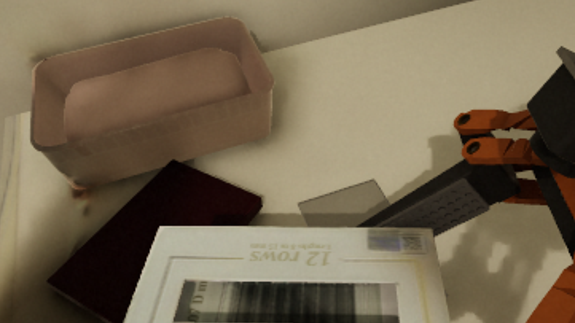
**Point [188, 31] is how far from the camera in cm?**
38.6 cm

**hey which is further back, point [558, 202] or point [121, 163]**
point [121, 163]

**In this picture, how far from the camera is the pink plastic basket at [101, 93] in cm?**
35.2 cm

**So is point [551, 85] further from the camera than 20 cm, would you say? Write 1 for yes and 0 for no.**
0

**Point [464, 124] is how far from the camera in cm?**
19.9 cm

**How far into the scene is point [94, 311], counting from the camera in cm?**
25.8 cm

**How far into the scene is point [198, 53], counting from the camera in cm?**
37.9 cm

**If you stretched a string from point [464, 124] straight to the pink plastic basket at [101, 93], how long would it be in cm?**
25.6 cm

